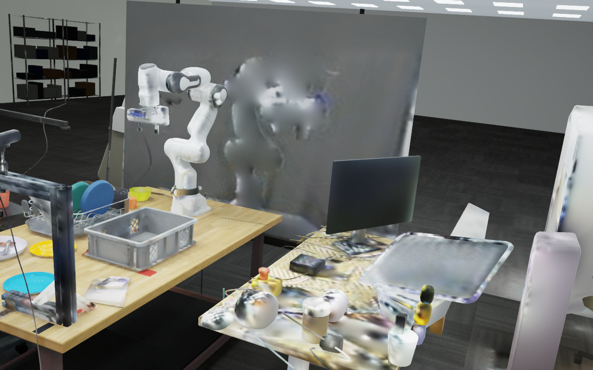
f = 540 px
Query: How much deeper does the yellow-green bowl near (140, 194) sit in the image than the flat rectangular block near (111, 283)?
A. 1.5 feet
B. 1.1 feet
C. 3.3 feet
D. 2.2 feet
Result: C
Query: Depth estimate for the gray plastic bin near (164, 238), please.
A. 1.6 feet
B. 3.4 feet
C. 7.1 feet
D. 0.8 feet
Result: C
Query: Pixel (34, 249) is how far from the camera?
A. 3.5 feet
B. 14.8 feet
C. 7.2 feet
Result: C
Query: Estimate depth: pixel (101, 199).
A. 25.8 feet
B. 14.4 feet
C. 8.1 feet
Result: C
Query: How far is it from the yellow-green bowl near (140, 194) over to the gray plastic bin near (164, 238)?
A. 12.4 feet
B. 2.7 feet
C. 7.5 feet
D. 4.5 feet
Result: B
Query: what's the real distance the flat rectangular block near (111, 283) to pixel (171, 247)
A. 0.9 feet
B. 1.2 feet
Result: B
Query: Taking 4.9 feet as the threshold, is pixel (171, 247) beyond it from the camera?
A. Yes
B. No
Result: A
